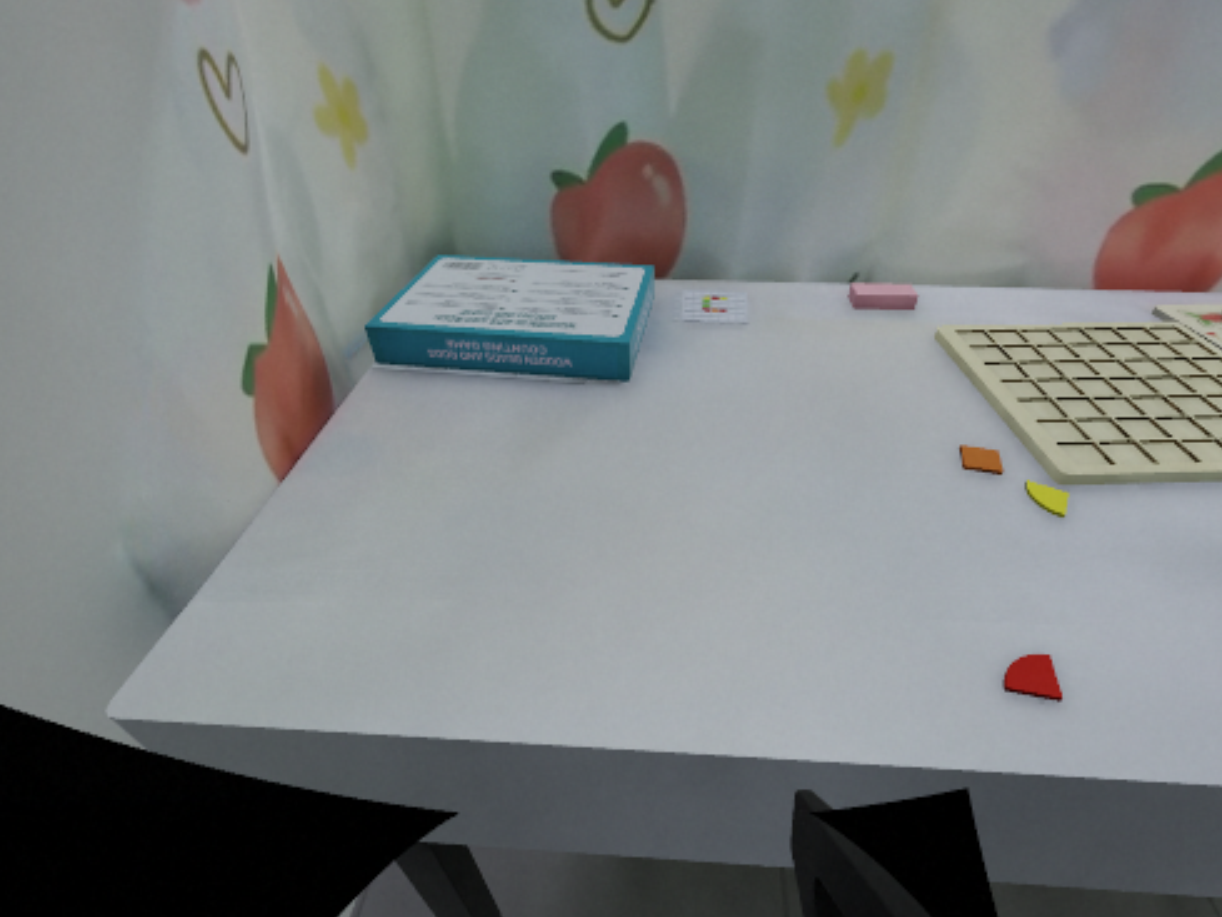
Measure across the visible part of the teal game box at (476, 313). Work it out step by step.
True size ~ 22.6 cm
Edge pixels: (382, 307), (646, 324)
Size in the image = sqrt((646 - 382)**2 + (324 - 307)**2) = 265 px
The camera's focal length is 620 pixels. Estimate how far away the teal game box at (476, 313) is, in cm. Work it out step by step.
Distance from the camera = focal length * true size / size in the image = 620 * 22.6 / 265 = 52.9 cm
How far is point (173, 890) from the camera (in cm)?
1.4
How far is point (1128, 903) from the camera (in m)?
0.880
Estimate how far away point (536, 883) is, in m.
0.903
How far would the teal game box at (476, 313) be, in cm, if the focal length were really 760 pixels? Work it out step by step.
Distance from the camera = focal length * true size / size in the image = 760 * 22.6 / 265 = 64.8 cm
